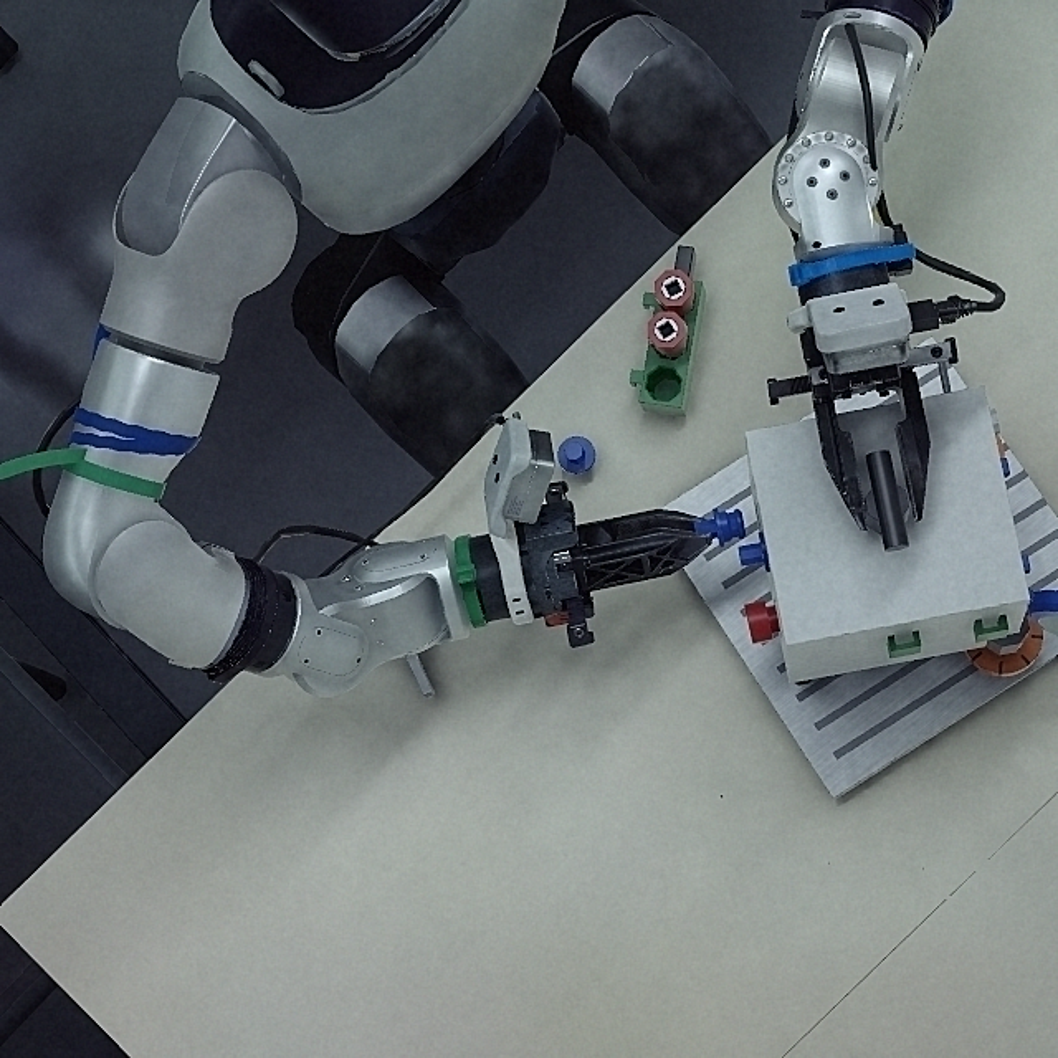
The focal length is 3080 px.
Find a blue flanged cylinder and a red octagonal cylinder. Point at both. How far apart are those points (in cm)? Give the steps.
Blue flanged cylinder: pixel (724, 531), depth ≈ 173.9 cm
Red octagonal cylinder: pixel (667, 291), depth ≈ 180.9 cm
Gap in the image plane ≈ 14.4 cm
Depth gap = 180.9 - 173.9 = 7.0 cm
Straight-line distance = √(gap in the image plane² + depth gap²) = √(14.4² + 7.0²) = 16.0 cm
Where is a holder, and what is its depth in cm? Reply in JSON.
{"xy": [662, 392], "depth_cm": 185.3}
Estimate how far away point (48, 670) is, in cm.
268.3
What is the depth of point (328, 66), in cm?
158.3
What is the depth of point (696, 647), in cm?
182.6
